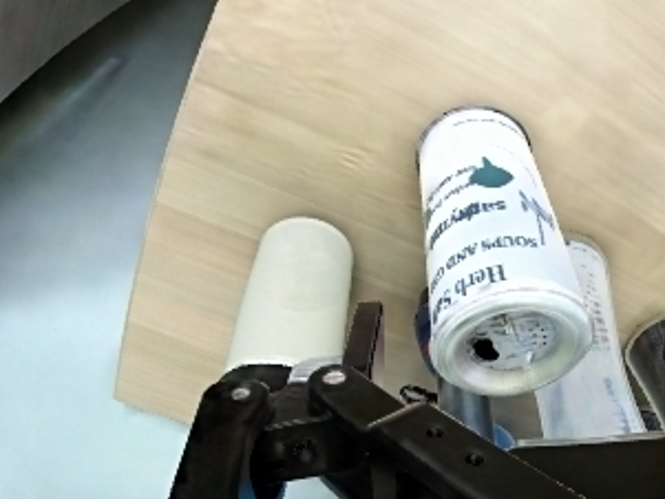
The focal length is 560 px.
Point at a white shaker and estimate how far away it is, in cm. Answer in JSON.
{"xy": [478, 294], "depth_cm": 14.9}
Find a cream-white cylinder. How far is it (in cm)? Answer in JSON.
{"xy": [317, 283], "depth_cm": 23.1}
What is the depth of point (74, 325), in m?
0.412
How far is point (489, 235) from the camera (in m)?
0.165
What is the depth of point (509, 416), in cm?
38.9
